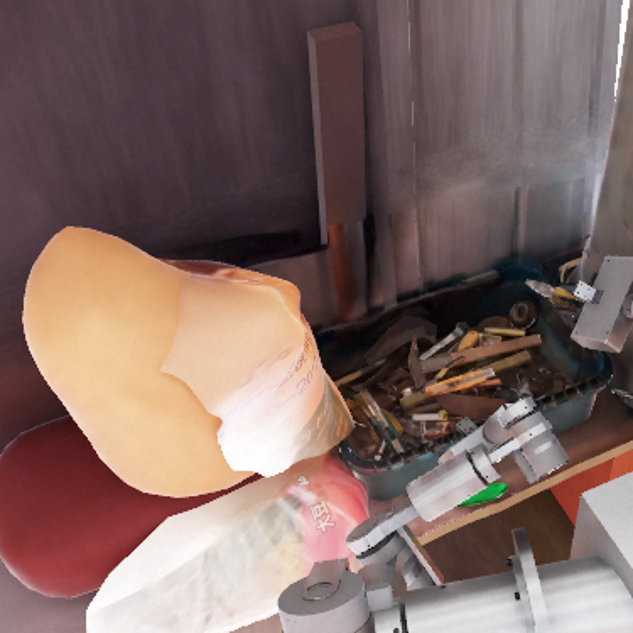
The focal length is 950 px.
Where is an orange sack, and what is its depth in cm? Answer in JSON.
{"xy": [112, 316], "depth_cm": 138.5}
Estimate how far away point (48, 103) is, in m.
1.559
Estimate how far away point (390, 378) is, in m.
2.124
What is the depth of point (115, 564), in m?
1.741
